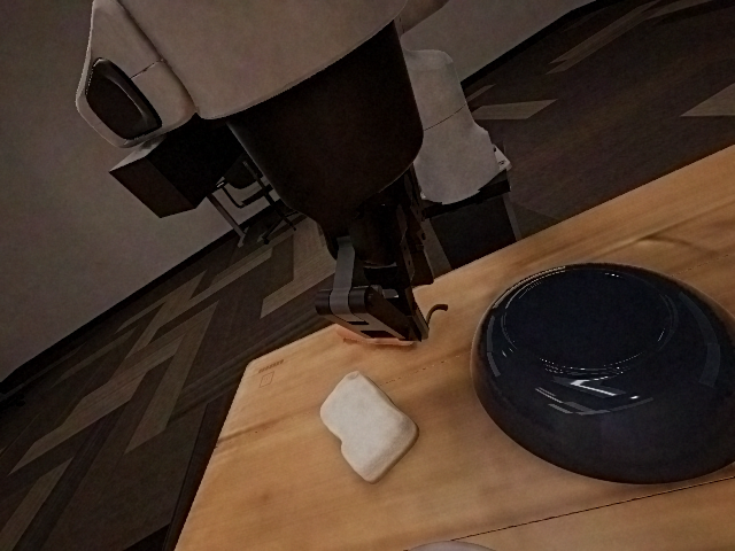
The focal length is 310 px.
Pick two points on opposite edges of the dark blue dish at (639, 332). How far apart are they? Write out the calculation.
Real size: about 16.9 cm
Edge pixels: (602, 261), (602, 480)
Size in pixels = 480 - 261 = 219 px
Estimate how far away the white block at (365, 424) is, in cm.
30.6
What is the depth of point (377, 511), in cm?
25.9
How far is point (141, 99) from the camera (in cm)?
10.7
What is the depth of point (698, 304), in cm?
21.1
